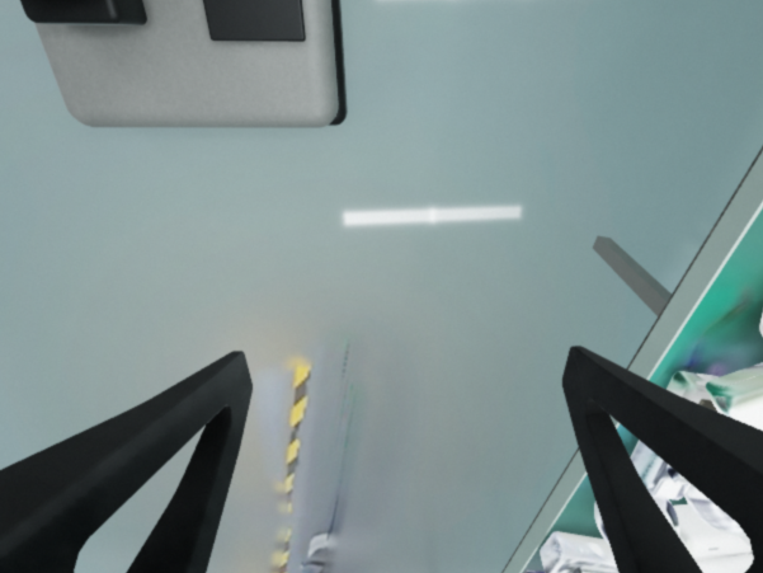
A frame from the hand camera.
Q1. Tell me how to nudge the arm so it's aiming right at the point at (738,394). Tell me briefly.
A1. 21.0 cm right and 11.3 cm down, then it's aligned.

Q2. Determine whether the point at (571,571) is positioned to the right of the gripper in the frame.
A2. Yep.

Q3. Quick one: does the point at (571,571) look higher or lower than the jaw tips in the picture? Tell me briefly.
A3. In the picture, the point at (571,571) appears lower than the jaw tips.

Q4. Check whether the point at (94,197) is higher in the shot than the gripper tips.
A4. Yep.

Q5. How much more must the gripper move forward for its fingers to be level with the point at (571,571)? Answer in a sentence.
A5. I'd say 11.4 cm.

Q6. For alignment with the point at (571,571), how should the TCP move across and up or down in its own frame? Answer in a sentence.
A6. To line the gripper up with the point at (571,571) in its own frame, it should move 16.4 cm right and 36.8 cm down.

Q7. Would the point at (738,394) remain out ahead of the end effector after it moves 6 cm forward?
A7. Yep.

